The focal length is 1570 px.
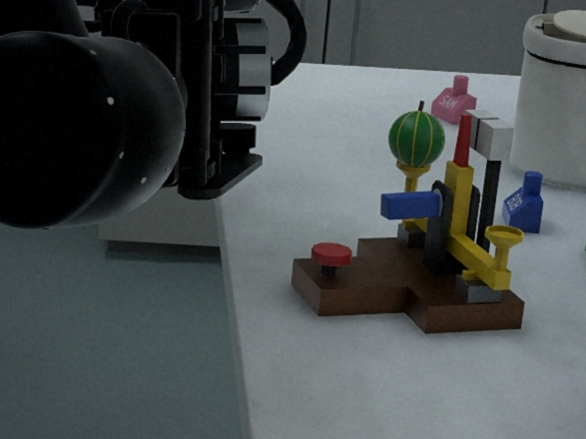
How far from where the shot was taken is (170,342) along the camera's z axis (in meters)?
2.67

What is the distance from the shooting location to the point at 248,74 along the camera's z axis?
2.915ft

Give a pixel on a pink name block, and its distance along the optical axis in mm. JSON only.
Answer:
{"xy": [452, 102], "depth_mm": 1503}

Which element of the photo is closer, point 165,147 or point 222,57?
point 165,147

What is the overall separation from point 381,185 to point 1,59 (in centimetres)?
68.1

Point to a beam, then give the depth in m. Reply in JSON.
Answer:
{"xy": [478, 257], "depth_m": 1.005}

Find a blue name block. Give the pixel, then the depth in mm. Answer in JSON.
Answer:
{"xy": [514, 213], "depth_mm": 1204}

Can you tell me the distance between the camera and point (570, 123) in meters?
1.31

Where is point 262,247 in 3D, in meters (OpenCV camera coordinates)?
(-0.022, 0.020, 1.125)

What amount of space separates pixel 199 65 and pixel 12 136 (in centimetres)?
18.6

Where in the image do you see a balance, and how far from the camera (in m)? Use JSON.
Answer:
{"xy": [399, 285], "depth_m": 1.023}

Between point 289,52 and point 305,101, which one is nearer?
point 289,52

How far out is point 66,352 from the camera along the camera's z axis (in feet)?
8.52

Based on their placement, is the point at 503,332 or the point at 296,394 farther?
the point at 503,332

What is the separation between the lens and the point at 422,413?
2.916 ft

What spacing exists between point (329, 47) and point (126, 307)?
606 mm

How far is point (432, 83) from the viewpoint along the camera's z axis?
1.65 meters

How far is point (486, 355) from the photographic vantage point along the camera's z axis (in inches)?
38.41

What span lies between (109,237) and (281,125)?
1587mm

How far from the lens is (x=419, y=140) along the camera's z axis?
1.08 m

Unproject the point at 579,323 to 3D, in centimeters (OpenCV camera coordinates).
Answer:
(19.0, 6.9, 104.0)
